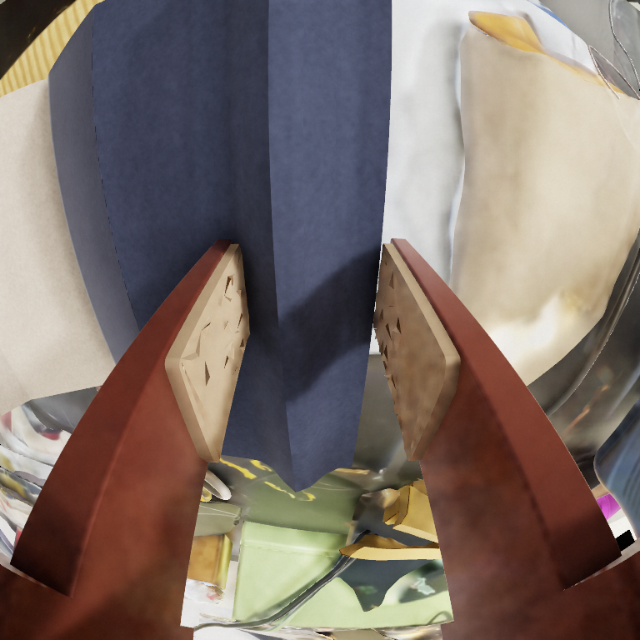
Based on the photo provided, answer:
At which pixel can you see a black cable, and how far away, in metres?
(341,567), 0.210 metres

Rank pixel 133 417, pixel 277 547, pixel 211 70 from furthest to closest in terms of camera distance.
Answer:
pixel 277 547, pixel 211 70, pixel 133 417

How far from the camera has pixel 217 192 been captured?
0.06 meters

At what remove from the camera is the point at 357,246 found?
0.07m

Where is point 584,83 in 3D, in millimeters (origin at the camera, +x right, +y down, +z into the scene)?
(93, -83, 61)

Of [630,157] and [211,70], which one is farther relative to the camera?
[630,157]

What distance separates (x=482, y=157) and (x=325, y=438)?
0.11 m

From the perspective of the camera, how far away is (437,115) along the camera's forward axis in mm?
88

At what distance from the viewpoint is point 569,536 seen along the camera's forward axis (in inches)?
0.59

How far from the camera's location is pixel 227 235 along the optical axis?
65 mm

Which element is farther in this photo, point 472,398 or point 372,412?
point 372,412

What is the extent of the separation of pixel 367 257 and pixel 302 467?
0.07 meters

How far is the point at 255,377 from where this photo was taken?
8.6 cm

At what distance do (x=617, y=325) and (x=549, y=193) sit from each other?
133mm

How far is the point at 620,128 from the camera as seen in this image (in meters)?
0.07

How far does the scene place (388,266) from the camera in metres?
0.06

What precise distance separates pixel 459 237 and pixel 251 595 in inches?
13.46

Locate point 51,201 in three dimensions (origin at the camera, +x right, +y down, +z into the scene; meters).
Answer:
(-0.112, -0.050, 0.093)
